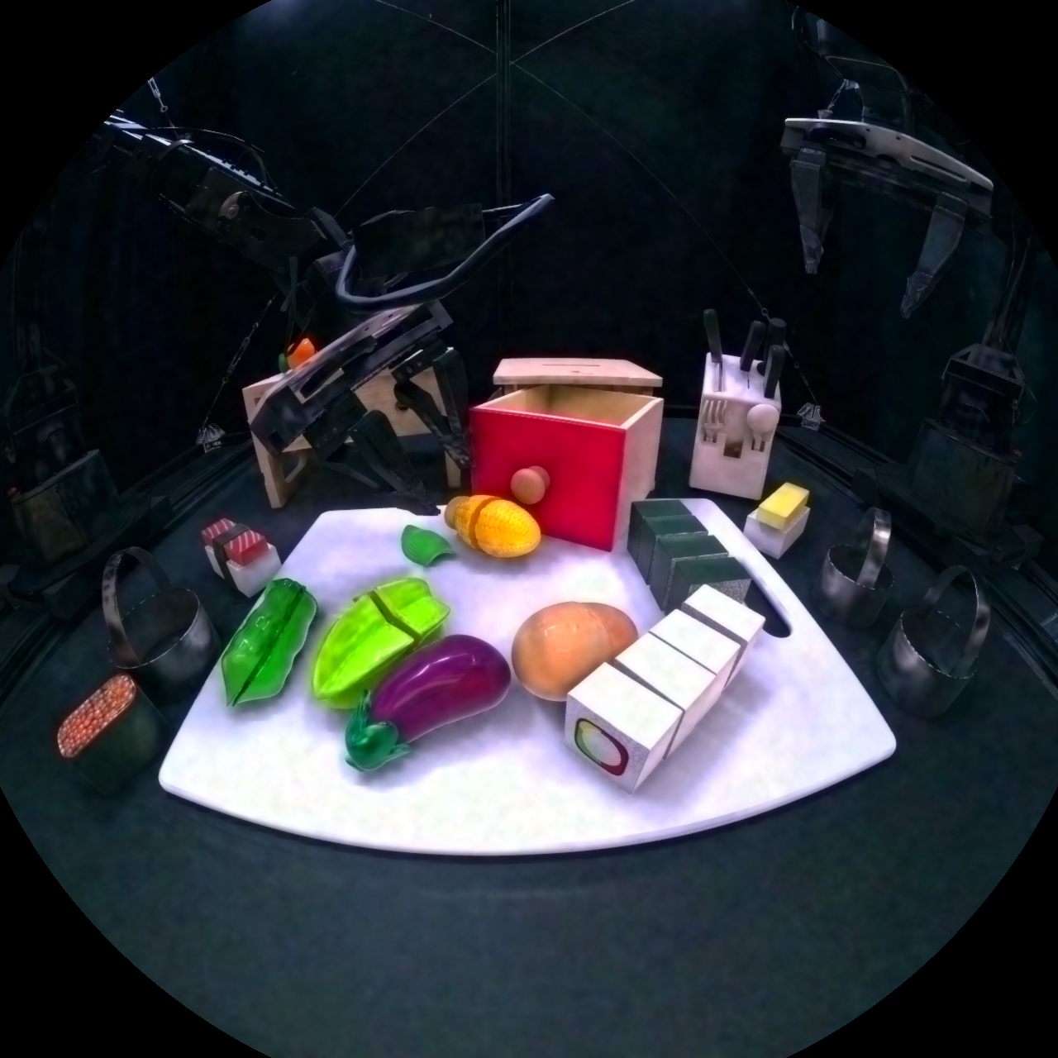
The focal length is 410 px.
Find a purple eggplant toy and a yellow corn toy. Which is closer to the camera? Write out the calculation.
Purple eggplant toy: at (376, 734), depth ≈ 13.0 cm
Yellow corn toy: at (493, 534), depth ≈ 25.2 cm
Comparison: 13.0 < 25.2
Closer to the camera: purple eggplant toy
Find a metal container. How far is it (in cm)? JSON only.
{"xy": [193, 655], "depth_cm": 16.6}
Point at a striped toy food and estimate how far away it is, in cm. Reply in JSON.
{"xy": [238, 559], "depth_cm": 22.8}
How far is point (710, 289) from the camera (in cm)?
55.8
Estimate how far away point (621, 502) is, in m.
0.271
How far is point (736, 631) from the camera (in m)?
0.154
